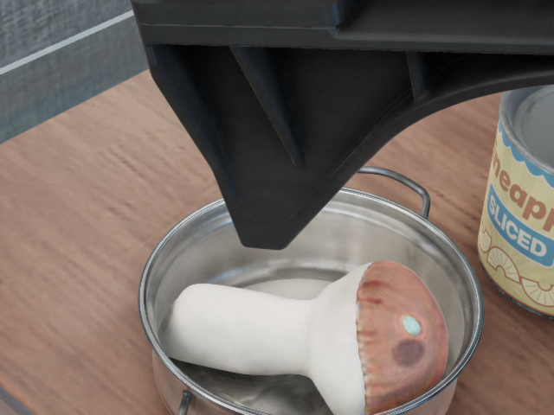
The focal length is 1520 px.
Of the two, the spot at pixel (257, 52) and the spot at pixel (133, 390), which is closest to the camera? Answer: spot at pixel (257, 52)
Which one is closer to the lens, the spot at pixel (460, 62) or the spot at pixel (437, 194), in this image? Answer: spot at pixel (460, 62)
does the spot at pixel (280, 170) sit closer to the lens than the spot at pixel (475, 244) does
Return a boolean. Answer: True
How far from the camera would you say the spot at pixel (428, 104) is? Measure in centimetres. Number only. Answer: 32.2
So how far is the spot at pixel (428, 104) from the spot at pixel (460, 62)? Measure in centimetres. Number only. Answer: 1.3
